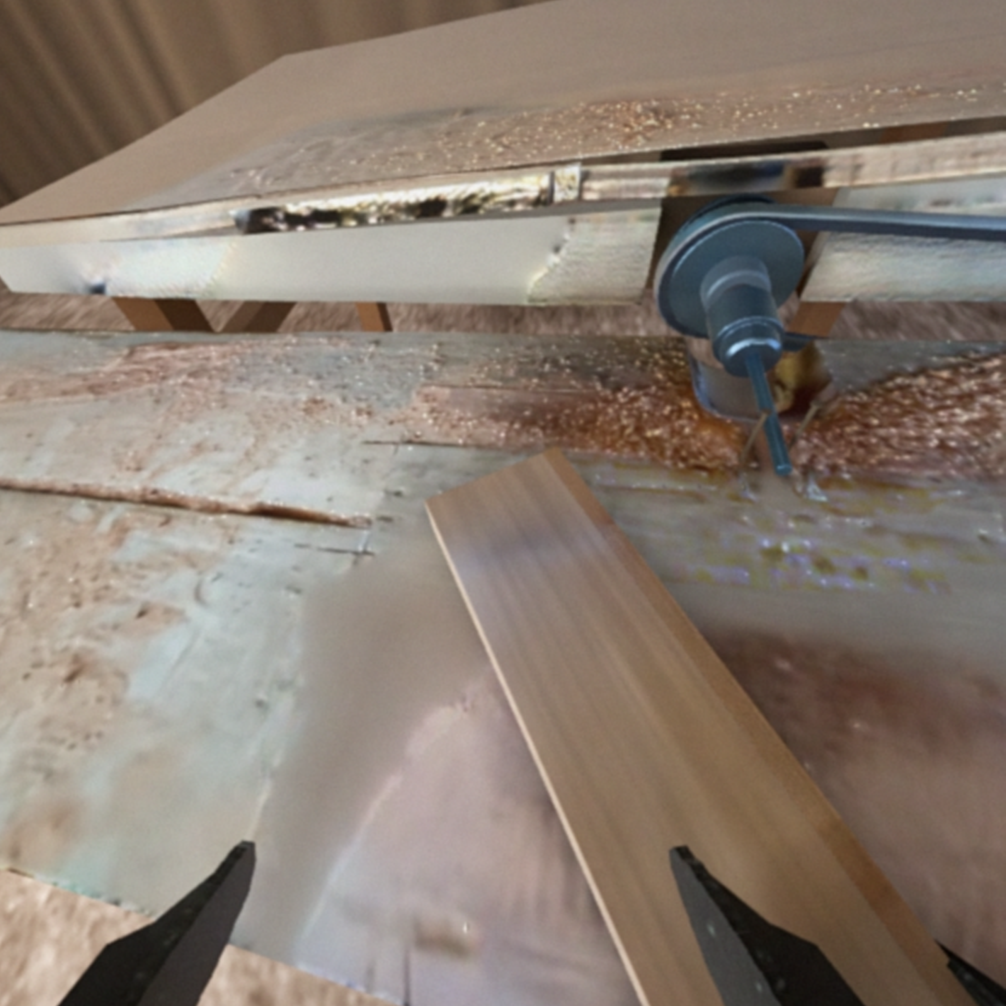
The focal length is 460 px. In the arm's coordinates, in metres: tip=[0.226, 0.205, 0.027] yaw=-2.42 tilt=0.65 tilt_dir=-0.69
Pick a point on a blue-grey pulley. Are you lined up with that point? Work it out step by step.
Blue-grey pulley: at (714, 281)
Where the gripper would land if lowered vertically: (481, 830)
Error right in the picture ≈ 0.181 m
Error up in the picture ≈ 0.323 m
Picture right, in the arm's axes = (cos(yaw), sin(yaw)) = (cos(-2.42), sin(-2.42)) = (-0.751, -0.661)
Picture up, in the arm's axes = (-sin(yaw), cos(yaw)) = (0.661, -0.751)
Move = error right · picture right + error up · picture up = 0.181 · (-0.751, -0.661) + 0.323 · (0.661, -0.751) = (0.078, -0.362) m
New position = tip + move = (0.226, 0.205) + (0.078, -0.362) = (0.304, -0.157) m
Length of the move = √(0.078² + (-0.362)²) = 0.370 m
Lined up (within 0.02 m)? 0.370 ≥ 0.02, so no
